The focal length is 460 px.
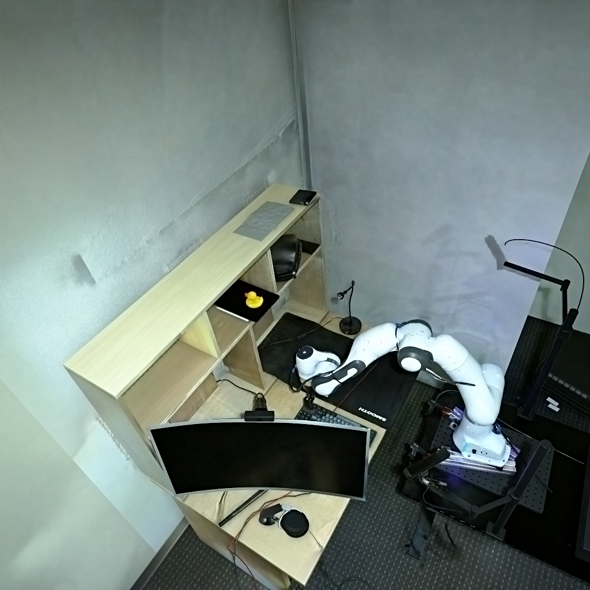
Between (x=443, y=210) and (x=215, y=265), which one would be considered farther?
(x=443, y=210)

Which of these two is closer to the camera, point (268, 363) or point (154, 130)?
point (154, 130)

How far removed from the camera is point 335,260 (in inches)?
110.47

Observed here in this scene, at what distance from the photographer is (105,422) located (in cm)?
170.9

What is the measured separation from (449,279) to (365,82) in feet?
3.508

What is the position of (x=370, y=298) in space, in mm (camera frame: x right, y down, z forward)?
(465, 23, 2853)

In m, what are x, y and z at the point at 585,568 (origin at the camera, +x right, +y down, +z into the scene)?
(1.020, 0.961, 1.620)

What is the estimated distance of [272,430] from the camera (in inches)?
60.49

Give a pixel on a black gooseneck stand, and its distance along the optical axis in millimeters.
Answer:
(356,325), 2474 millimeters

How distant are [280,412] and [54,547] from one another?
102.1 centimetres

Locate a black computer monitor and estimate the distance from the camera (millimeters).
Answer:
(242,443), 1592 millimeters

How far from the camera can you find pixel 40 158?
1.249 meters

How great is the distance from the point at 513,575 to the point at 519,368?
1299 mm

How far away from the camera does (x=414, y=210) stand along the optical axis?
89.58 inches

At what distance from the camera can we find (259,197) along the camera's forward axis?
209.0 cm

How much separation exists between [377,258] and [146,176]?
1434 mm

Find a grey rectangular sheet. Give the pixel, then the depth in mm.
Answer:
(260, 224), 1930 mm

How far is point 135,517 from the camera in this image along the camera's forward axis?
7.021ft

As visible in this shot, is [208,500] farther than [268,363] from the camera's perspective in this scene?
No

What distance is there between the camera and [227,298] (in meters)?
2.013
